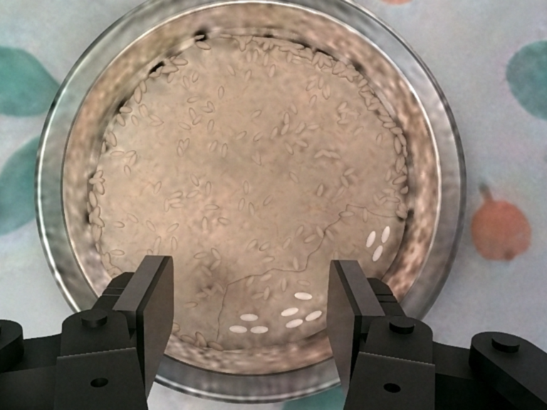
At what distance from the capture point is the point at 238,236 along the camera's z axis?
0.190 metres

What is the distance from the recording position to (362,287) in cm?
13.5

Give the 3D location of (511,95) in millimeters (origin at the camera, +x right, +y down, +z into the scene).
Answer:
(92, -42, 223)

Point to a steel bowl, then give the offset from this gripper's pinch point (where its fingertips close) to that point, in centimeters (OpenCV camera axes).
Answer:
(62, 190), offset (-5.9, -2.9, 2.3)

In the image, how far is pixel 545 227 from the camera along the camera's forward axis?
0.219m

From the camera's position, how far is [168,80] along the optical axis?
0.638ft

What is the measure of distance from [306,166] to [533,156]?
9.4cm

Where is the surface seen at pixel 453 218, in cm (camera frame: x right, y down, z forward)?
(5.6, 0.4, 17.9)

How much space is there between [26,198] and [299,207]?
0.103 m

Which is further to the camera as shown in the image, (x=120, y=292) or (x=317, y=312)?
(x=317, y=312)

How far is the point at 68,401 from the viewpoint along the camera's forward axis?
7.7cm

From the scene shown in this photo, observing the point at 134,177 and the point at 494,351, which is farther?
the point at 134,177

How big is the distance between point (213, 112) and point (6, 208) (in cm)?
8.7

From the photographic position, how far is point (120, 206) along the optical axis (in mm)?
188

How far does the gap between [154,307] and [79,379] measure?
0.048m

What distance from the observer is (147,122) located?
193 millimetres

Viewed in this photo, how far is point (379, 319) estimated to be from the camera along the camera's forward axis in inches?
4.57

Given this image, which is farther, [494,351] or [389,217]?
[389,217]
